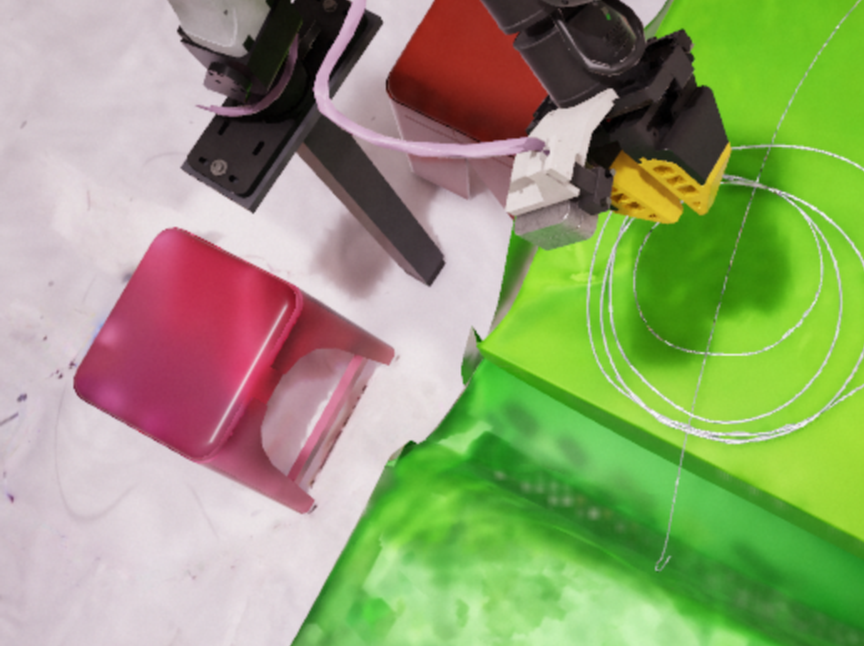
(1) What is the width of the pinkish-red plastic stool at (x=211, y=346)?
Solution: Roughly 1.0 feet.
